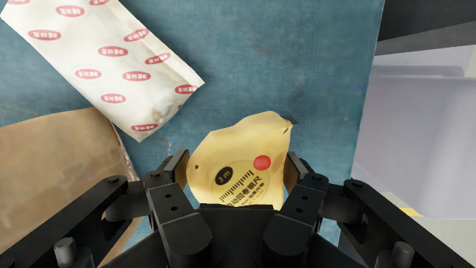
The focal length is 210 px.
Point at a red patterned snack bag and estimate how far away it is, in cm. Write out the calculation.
Position in the image: (149, 77)
Endpoints: (69, 81), (131, 14)
Size in the image = sqrt((131 - 69)^2 + (81 - 14)^2) = 91 px
Real size: about 8.4 cm
Depth = focal length * real size / size in the image = 210 * 8.4 / 91 = 19.4 cm
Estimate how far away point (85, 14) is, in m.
0.175
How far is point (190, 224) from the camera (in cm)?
6.3
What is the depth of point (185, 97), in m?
0.206
